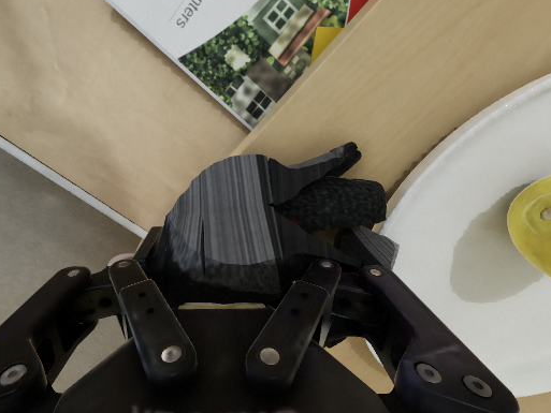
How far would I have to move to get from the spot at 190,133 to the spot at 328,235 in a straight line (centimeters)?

11.6 cm

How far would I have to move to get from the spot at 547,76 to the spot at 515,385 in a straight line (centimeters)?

25.4 cm

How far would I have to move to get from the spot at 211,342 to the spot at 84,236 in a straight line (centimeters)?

31.6 cm

